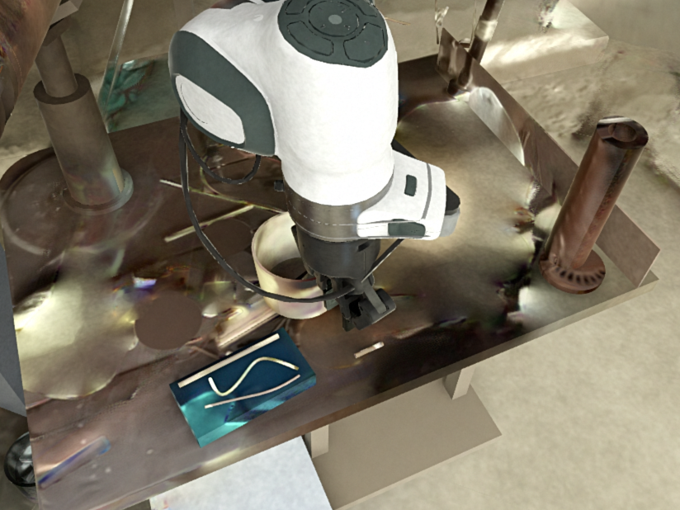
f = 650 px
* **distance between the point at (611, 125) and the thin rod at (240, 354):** 470 millimetres
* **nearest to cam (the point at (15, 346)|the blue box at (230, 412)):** the blue box at (230, 412)
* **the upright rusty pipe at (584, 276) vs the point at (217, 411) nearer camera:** the point at (217, 411)
